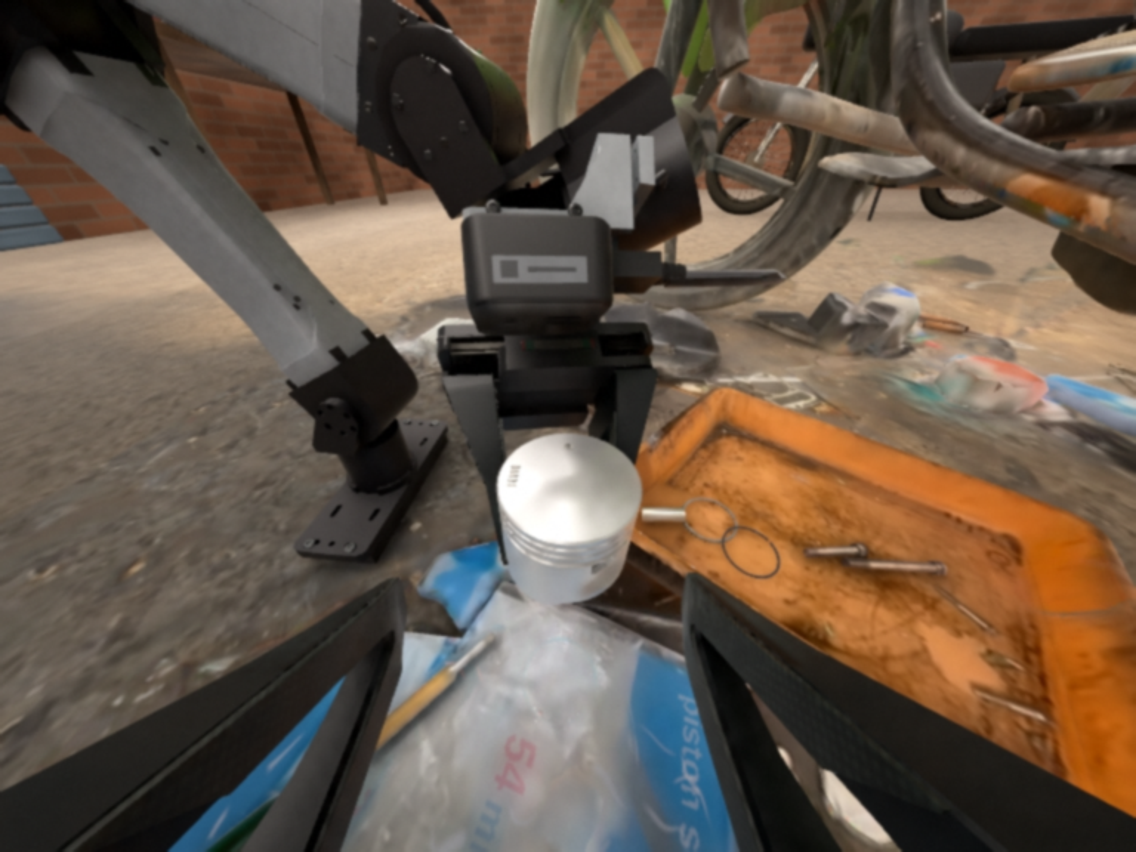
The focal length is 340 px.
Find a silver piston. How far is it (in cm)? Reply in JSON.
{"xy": [580, 511], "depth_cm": 11.6}
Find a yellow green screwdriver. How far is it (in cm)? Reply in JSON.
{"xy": [407, 709], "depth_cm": 21.6}
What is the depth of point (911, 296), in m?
0.721
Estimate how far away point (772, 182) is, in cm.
58.1
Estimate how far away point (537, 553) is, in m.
0.115
